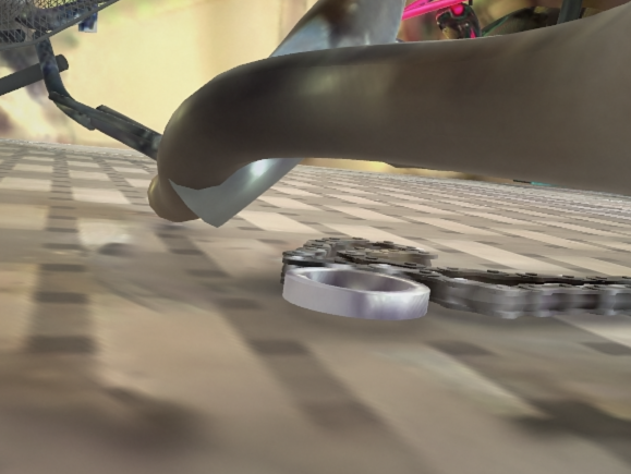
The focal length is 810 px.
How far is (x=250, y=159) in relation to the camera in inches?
7.99

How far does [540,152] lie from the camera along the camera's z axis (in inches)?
4.30

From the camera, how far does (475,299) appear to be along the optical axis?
0.22 m

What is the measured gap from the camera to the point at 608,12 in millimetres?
97

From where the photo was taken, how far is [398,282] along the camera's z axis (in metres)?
0.22

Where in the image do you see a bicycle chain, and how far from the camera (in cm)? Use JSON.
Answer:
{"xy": [494, 301], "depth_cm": 21.5}

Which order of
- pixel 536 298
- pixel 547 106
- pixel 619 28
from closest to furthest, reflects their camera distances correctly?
pixel 619 28
pixel 547 106
pixel 536 298

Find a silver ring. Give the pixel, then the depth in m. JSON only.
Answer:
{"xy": [301, 291], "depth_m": 0.201}

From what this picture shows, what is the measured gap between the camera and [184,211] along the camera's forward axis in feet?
0.95

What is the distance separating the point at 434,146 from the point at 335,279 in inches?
3.60

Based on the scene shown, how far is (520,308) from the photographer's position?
21.9 centimetres

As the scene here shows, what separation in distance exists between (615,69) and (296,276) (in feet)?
0.47

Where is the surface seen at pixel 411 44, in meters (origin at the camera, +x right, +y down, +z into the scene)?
(0.018, -0.036, 0.150)

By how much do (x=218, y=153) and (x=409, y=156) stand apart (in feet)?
0.23

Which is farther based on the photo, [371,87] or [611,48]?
[371,87]

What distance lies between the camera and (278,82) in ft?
0.57

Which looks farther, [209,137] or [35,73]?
[35,73]

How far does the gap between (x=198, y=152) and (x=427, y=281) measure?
0.241ft

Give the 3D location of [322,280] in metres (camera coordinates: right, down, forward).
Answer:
(0.002, 0.012, 0.224)
